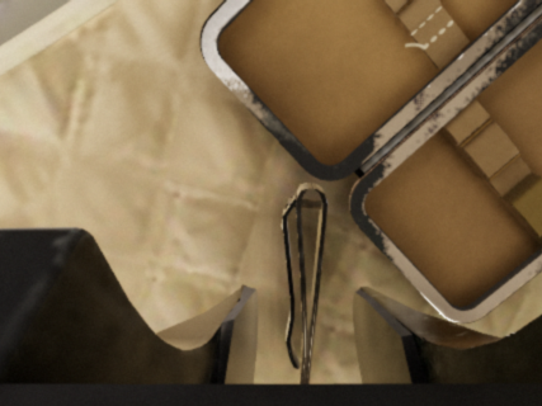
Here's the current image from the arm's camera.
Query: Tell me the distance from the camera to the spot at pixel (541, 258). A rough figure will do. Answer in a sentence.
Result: By my estimate, the spot at pixel (541, 258) is 13 centimeters from the camera.
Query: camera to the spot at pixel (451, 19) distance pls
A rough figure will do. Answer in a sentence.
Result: The depth at the spot at pixel (451, 19) is 12 centimeters.
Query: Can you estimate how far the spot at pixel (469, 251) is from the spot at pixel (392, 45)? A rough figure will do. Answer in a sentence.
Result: The distance of the spot at pixel (392, 45) from the spot at pixel (469, 251) is about 7 centimeters.
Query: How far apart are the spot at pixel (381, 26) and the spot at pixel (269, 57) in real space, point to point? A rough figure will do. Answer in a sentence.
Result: A string stretched from the spot at pixel (381, 26) to the spot at pixel (269, 57) would measure 3 centimeters.
